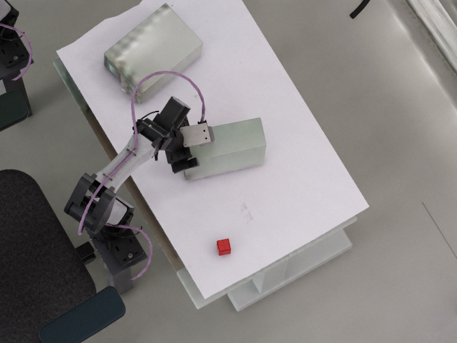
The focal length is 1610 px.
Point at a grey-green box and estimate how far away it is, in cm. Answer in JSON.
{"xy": [166, 51], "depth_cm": 424.0}
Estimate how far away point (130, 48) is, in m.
4.237
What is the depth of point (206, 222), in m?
4.205
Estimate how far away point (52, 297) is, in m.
4.278
